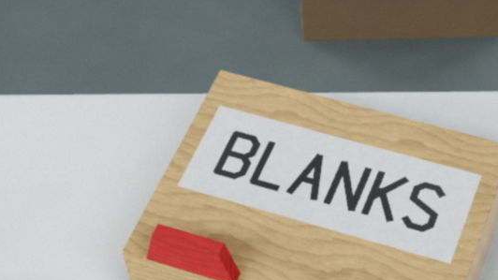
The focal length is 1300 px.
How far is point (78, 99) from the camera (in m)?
0.712
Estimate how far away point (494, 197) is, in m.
0.605
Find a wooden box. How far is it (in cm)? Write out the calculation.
Location: (388, 276)
Edge pixels: (163, 175), (480, 273)
Size in pixels = sqrt((480 - 163)**2 + (273 - 175)**2) = 332 px
True size ~ 15.6 cm
Depth = focal length * true size / size in pixels = 1300 * 15.6 / 332 = 61.1 cm
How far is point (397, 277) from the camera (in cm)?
57.9
